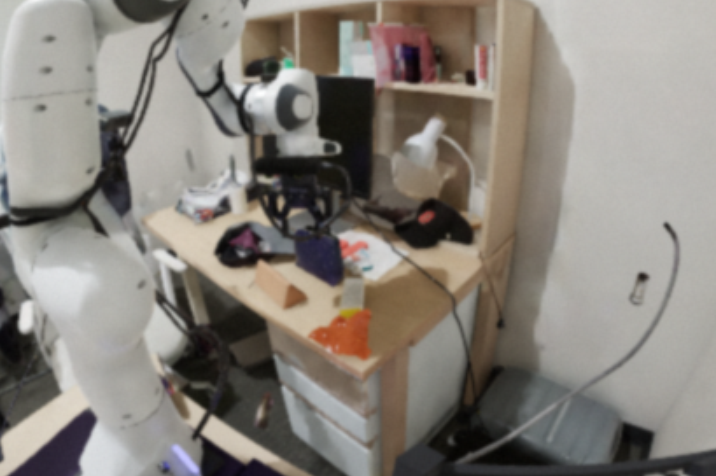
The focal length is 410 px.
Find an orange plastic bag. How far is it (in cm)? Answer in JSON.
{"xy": [356, 333], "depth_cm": 84.1}
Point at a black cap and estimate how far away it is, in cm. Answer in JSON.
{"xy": [435, 216], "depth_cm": 127.5}
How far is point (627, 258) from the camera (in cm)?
113.8
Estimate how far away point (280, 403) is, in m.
1.549
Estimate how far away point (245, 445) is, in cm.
56.7
